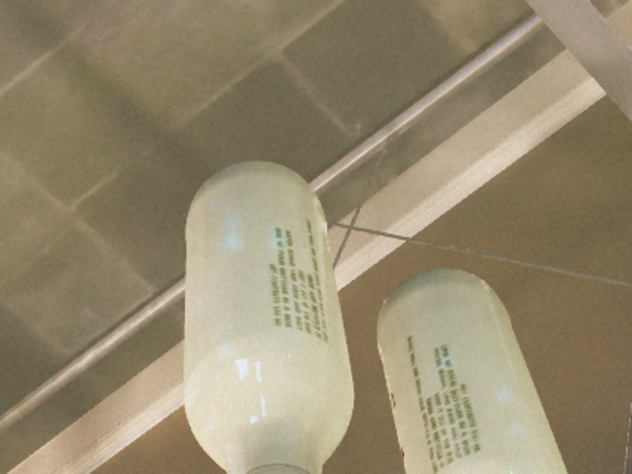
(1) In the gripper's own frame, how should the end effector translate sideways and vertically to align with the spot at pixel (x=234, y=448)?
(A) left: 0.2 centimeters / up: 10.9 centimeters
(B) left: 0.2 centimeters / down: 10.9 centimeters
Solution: B
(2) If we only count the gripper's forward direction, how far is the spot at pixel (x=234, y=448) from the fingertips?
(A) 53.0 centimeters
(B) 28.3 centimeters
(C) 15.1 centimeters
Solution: C
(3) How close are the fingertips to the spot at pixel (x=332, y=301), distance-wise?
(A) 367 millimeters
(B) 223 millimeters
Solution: B
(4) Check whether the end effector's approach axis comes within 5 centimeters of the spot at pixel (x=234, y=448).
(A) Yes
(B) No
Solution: B
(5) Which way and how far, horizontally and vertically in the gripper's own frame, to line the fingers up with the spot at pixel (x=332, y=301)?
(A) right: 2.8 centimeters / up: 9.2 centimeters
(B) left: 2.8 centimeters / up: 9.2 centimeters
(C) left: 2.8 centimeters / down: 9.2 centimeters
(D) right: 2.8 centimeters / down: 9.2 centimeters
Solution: D
